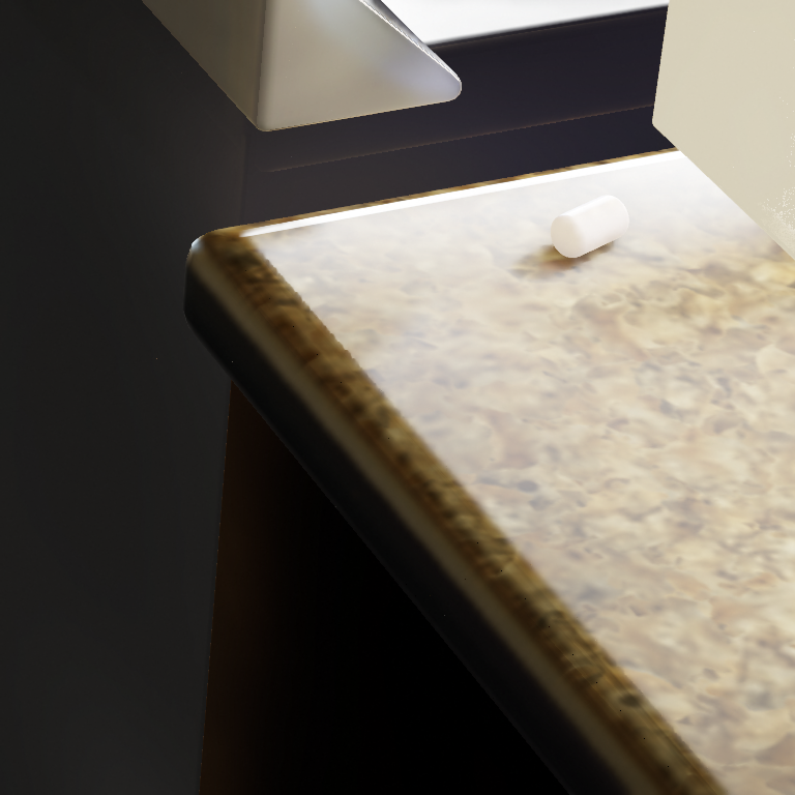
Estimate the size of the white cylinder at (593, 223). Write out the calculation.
True size ≈ 2.8 cm
Endpoints: (552, 243), (626, 209)
Size in the image = √((626 - 552)² + (243 - 209)²) = 81 px
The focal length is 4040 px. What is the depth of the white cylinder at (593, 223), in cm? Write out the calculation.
Distance = focal length · true size / size in the image = 4040 · 2.8 / 81 = 139.7 cm
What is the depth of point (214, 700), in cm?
147.3
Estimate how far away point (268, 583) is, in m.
1.408
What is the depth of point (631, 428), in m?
1.294
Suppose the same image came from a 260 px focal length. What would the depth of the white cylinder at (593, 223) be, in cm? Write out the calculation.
Distance = focal length · true size / size in the image = 260 · 2.8 / 81 = 9.0 cm
